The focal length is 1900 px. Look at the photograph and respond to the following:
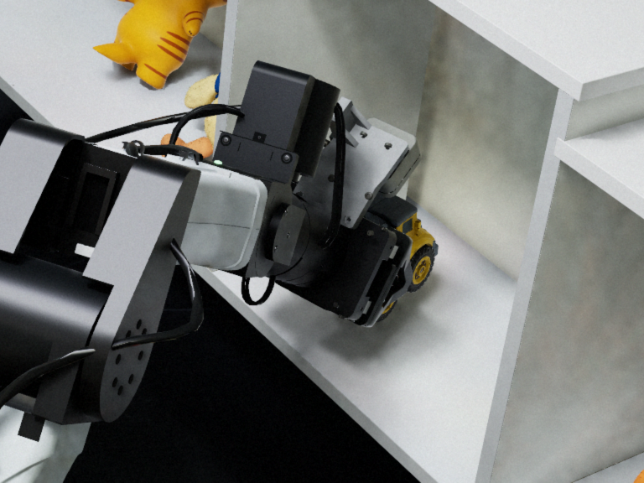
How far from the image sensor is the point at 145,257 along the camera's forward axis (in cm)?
86.7

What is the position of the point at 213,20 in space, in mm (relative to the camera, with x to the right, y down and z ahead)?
(-96, -196, 1684)

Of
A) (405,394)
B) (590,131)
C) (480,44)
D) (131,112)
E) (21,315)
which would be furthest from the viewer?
(131,112)

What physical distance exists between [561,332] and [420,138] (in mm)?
374

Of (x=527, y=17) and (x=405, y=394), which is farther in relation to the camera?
(x=405, y=394)

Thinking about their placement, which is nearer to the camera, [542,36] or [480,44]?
[542,36]

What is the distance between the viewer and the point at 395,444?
1.251 meters

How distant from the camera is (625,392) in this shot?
4.006ft

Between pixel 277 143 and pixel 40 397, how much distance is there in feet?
1.116

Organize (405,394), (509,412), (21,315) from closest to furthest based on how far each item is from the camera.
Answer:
(21,315) < (509,412) < (405,394)

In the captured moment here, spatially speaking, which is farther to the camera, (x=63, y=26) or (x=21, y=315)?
(x=63, y=26)

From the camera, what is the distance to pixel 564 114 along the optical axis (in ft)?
3.409

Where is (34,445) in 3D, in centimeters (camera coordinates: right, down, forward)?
(-13.0, 9.2, 86.0)

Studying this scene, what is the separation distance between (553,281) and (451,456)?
18.9 centimetres

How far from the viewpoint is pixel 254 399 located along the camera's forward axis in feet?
4.657

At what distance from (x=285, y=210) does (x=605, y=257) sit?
0.632 feet

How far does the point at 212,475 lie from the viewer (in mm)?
1342

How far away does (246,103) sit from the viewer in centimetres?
116.0

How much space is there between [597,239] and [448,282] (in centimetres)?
31.4

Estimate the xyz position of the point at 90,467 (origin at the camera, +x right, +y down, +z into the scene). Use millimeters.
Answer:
(-163, 158, 1333)

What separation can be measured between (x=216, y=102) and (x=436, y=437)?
0.376 m

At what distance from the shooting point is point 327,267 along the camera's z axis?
4.075 feet

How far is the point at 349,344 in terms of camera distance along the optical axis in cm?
133.6
